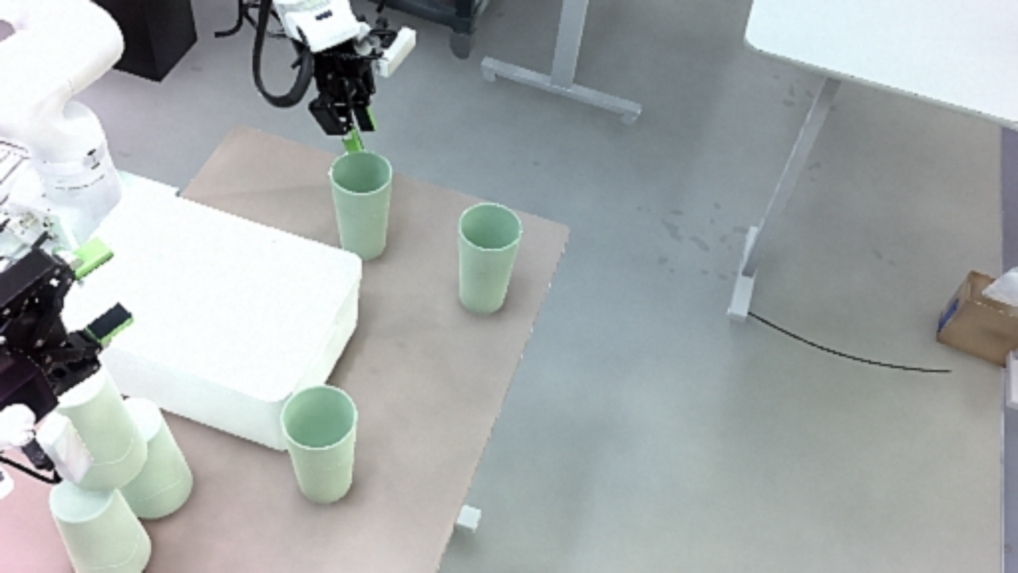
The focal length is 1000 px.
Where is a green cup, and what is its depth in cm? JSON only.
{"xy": [366, 213], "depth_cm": 143.4}
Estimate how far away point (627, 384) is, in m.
2.524
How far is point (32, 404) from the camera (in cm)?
80.0
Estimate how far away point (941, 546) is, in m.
2.331
